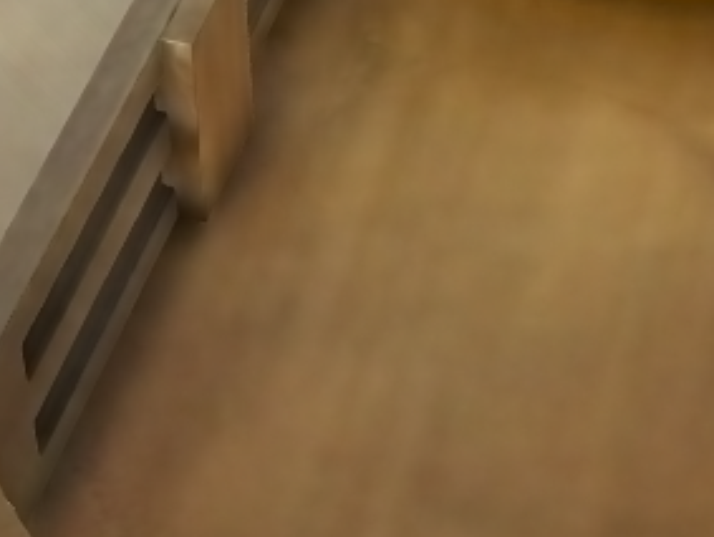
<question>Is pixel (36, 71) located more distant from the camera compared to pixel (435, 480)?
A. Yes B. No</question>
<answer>A</answer>
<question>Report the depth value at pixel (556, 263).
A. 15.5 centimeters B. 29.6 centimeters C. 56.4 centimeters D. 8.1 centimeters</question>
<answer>C</answer>
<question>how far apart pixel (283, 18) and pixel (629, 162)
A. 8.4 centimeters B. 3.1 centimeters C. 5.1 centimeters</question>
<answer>A</answer>
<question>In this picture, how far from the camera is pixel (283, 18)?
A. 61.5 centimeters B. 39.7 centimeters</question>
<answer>A</answer>
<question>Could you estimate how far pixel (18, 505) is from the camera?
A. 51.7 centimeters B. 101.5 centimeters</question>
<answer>A</answer>
